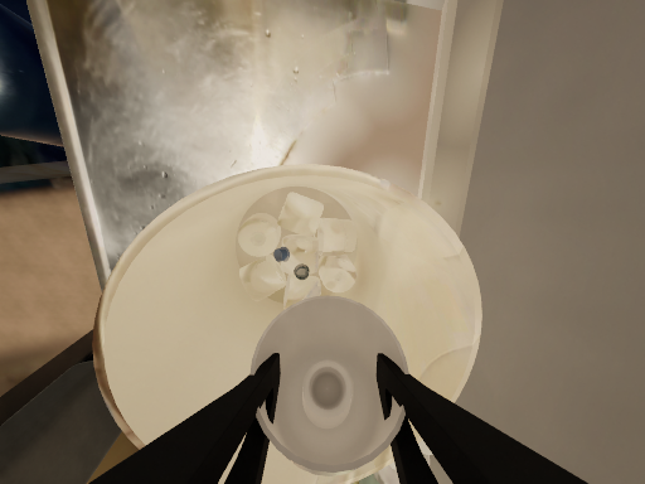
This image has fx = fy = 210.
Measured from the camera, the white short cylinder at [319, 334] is 0.127m away.
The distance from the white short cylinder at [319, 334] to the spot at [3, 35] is 0.777m.
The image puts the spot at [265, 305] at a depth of 0.358m.
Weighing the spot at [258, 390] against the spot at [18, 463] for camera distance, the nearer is the spot at [258, 390].
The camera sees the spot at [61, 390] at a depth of 0.408m.
